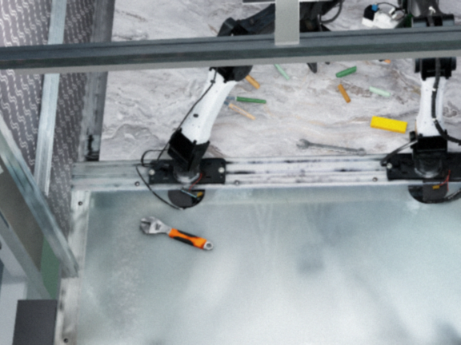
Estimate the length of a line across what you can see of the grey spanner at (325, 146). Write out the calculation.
Actual span ≈ 15.8 cm
Opposite edges: (304, 144), (366, 151)
Apparent span = √((366 - 304)² + (151 - 144)²) = 62 px
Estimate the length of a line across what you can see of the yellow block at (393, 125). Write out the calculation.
Actual span ≈ 9.0 cm
Opposite edges: (371, 121), (406, 128)
Apparent span = √((406 - 371)² + (128 - 121)²) = 36 px
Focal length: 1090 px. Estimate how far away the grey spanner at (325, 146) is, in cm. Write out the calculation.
Depth = focal length · actual span / apparent span = 1090 · 15.8 / 62 = 277.8 cm
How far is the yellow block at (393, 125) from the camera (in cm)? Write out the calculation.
Depth = focal length · actual span / apparent span = 1090 · 9.0 / 36 = 272.5 cm
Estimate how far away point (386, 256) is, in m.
2.623
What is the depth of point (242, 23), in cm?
254.9
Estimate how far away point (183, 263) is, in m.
2.699
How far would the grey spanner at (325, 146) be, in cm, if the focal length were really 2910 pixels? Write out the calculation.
Depth = focal length · actual span / apparent span = 2910 · 15.8 / 62 = 741.6 cm
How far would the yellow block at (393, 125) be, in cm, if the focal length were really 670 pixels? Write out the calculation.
Depth = focal length · actual span / apparent span = 670 · 9.0 / 36 = 167.5 cm
